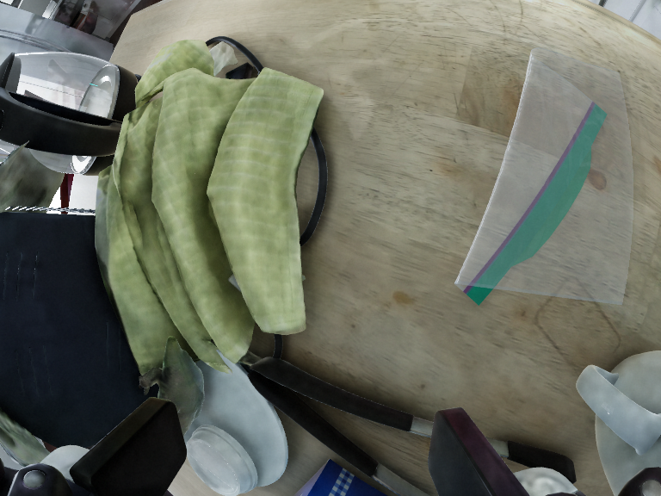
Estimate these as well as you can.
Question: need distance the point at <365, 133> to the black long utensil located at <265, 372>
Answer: About 18.7 centimetres

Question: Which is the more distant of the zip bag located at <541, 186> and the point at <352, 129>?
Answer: The point at <352, 129>

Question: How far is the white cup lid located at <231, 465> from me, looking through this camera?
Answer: About 21.1 centimetres

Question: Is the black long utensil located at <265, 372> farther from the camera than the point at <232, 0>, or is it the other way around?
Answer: The point at <232, 0>

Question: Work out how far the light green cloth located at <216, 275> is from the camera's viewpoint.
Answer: About 20.4 centimetres

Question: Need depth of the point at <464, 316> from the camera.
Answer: About 17.2 centimetres

